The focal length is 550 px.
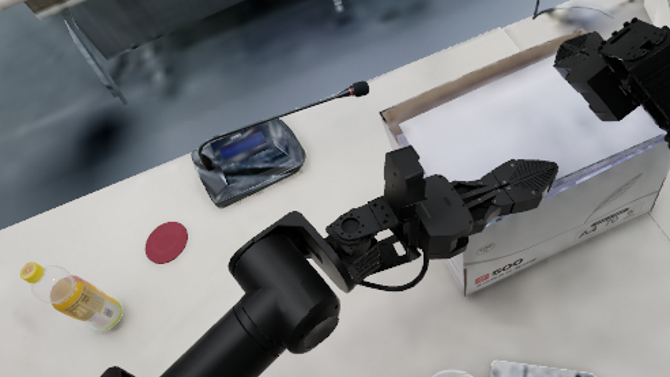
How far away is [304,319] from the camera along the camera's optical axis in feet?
1.843

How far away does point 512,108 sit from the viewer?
2.579 feet

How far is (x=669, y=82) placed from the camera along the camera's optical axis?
0.420 m

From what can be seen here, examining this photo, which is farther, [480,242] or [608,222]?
[608,222]

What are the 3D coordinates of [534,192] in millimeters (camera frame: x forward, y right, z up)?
(627, 229, -5)

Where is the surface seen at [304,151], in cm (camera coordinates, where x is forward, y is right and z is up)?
(111.0, -6.1, 7.4)

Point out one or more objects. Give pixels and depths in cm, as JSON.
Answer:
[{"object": "red round coaster", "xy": [174, 238], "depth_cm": 109.2}, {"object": "bottle", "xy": [86, 308], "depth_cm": 95.2}]

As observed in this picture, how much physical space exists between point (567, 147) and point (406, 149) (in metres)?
0.279

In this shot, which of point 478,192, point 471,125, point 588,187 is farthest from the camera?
point 471,125

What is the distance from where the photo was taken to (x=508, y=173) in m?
0.646

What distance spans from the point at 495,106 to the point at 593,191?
18.0 cm

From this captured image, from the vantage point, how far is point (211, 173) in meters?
1.113

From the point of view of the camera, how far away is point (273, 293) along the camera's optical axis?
582mm

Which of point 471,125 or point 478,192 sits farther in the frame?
point 471,125

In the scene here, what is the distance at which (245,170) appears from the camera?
1.096 meters

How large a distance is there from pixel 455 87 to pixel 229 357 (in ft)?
1.675

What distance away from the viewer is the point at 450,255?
62.4 centimetres

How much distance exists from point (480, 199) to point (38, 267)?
681 mm
